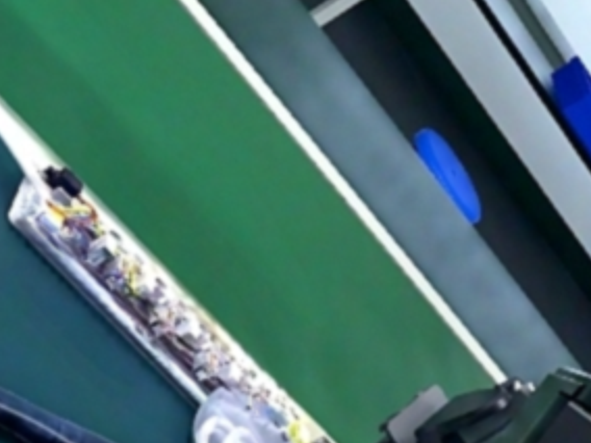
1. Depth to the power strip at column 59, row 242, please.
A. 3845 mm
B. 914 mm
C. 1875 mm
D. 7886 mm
B.
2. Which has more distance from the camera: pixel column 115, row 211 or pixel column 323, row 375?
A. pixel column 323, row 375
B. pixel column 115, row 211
A.
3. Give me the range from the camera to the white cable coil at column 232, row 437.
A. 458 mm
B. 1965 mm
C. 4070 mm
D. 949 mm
D.
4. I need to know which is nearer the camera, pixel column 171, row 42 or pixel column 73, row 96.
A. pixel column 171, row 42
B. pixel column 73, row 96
B.
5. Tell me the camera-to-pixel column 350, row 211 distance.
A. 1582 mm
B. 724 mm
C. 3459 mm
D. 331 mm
A.
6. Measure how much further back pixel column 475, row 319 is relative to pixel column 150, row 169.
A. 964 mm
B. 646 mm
B.
